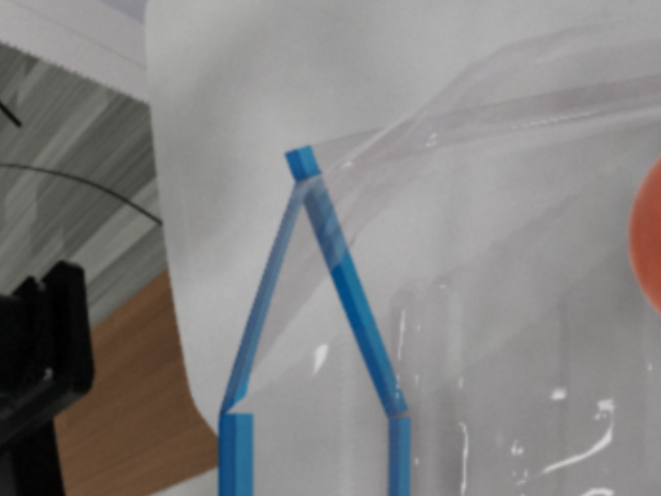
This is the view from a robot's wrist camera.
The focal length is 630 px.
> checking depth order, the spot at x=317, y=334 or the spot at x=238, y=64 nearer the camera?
the spot at x=317, y=334
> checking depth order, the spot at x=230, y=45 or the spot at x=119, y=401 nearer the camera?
the spot at x=230, y=45
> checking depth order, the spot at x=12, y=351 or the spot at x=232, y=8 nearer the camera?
the spot at x=12, y=351
